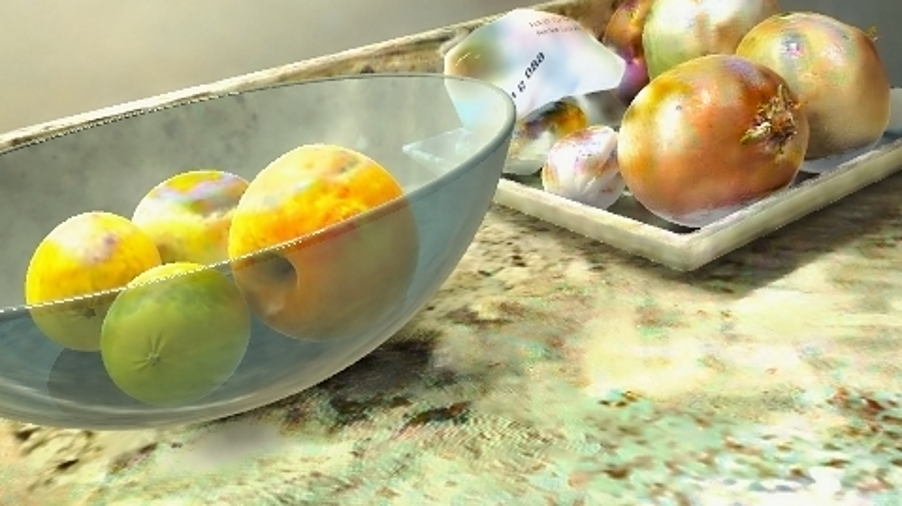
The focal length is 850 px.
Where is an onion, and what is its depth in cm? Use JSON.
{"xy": [742, 143], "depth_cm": 40.7}
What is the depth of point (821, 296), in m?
0.388
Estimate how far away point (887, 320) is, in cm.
36.2
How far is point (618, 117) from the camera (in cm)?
68.3
